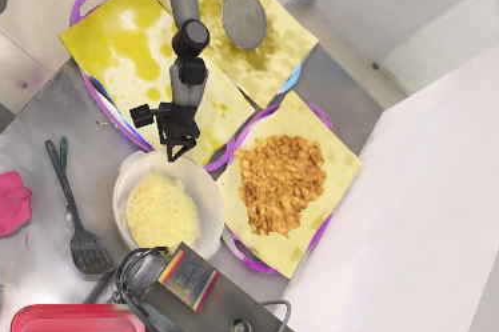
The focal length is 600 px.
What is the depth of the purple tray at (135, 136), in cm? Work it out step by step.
Real size ≈ 26.5 cm
Opposite edges: (74, 62), (144, 150)
Apparent size = sqrt((144 - 74)^2 + (150 - 62)^2) = 112 px
Distance from the camera = focal length * real size / apparent size = 600 * 26.5 / 112 = 142.0 cm
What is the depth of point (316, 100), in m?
1.78
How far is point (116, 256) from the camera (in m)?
1.41
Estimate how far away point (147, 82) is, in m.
1.53
